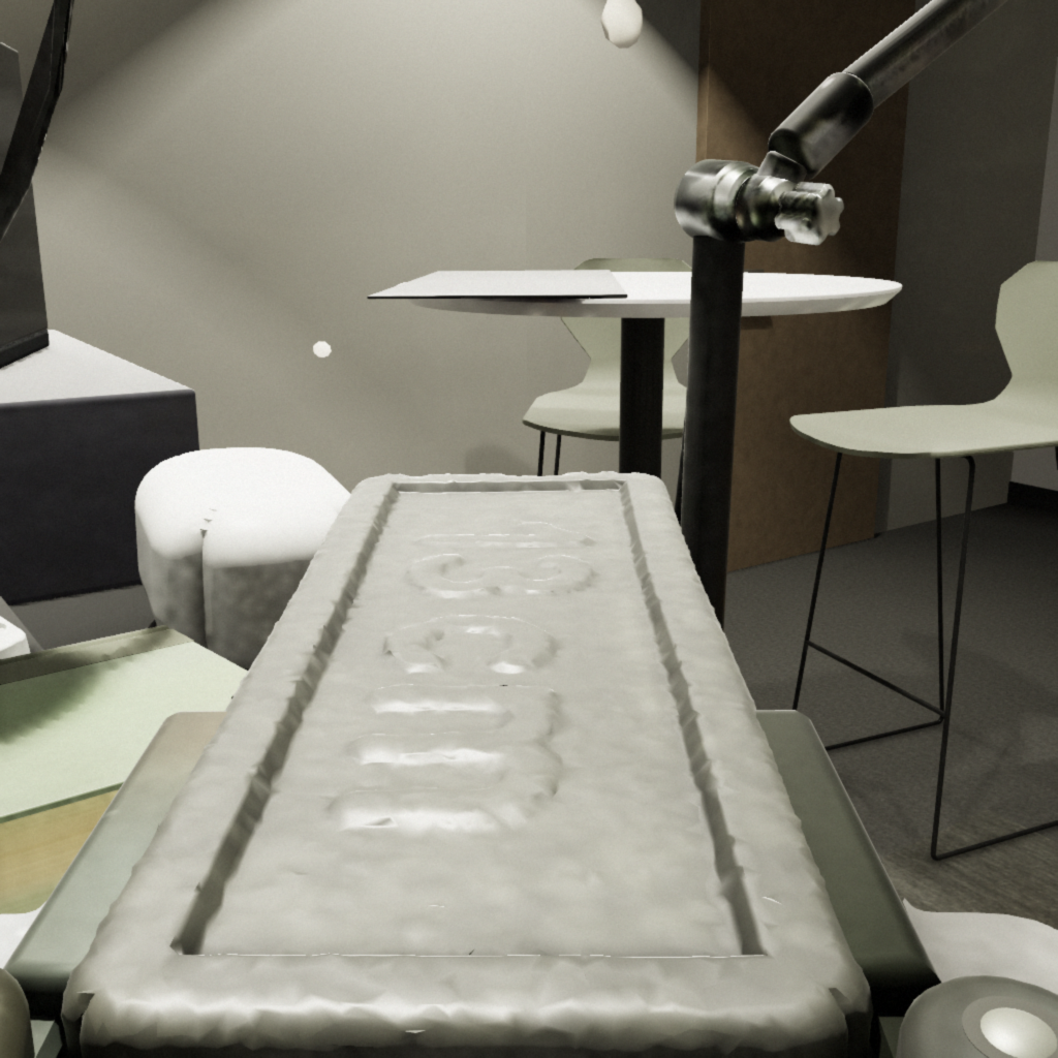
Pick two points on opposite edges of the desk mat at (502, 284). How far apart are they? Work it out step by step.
Real size ≈ 32.8 cm
Edge pixels: (397, 285), (619, 283)
Apparent size = √((619 - 397)² + (285 - 283)²) = 222 px
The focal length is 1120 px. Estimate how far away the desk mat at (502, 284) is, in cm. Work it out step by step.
Depth = focal length · real size / apparent size = 1120 · 32.8 / 222 = 165.5 cm
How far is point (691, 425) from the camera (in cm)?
44.3
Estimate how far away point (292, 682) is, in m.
0.107
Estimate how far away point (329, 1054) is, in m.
0.065
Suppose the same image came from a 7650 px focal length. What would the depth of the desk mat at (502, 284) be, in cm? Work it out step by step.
Depth = focal length · real size / apparent size = 7650 · 32.8 / 222 = 1130.3 cm
